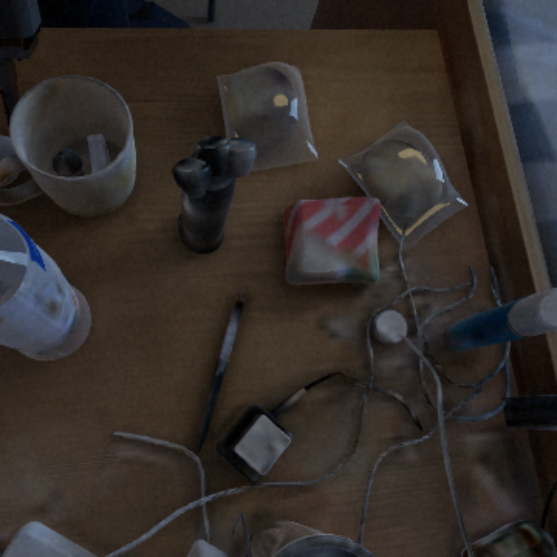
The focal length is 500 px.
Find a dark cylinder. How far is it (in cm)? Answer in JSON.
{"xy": [206, 237], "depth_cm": 39.2}
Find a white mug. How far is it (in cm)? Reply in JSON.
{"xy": [62, 99], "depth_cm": 39.0}
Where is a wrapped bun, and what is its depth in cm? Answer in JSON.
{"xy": [415, 200], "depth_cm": 43.0}
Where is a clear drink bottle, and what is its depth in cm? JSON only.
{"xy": [11, 287], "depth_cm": 24.0}
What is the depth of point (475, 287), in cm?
44.9
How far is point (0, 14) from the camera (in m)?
0.322
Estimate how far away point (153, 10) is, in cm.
106.5
